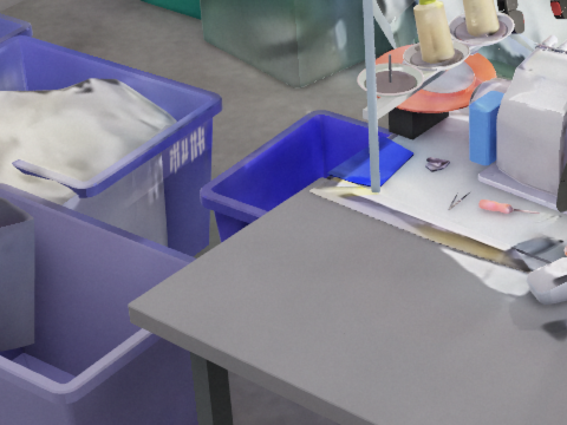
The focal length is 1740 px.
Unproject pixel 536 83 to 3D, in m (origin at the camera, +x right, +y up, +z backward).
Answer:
(0.478, 0.244, -3.282)

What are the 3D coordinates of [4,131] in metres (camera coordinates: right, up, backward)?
(-0.685, 0.198, -4.270)

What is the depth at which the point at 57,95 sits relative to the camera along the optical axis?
4.429 metres

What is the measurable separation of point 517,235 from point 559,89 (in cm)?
28.7

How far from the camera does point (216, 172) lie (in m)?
4.965

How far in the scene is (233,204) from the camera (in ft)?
12.906

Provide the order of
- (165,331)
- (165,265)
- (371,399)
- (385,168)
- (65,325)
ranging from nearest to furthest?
(371,399) < (165,331) < (385,168) < (165,265) < (65,325)

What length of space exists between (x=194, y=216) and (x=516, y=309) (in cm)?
165.7

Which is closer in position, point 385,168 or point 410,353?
point 410,353

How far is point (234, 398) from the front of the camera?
4.073 m

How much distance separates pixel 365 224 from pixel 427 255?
0.520ft

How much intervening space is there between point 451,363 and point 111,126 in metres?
1.661

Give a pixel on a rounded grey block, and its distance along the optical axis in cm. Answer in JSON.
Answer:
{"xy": [565, 278], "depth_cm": 301.1}

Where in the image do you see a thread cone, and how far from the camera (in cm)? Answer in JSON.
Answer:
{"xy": [440, 37], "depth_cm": 338.6}

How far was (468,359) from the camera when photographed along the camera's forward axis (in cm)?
290.4

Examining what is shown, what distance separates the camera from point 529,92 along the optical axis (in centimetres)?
328.4

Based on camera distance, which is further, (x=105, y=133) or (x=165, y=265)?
(x=105, y=133)

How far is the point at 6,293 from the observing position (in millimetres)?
4115

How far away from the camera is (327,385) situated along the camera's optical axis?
286.9 centimetres
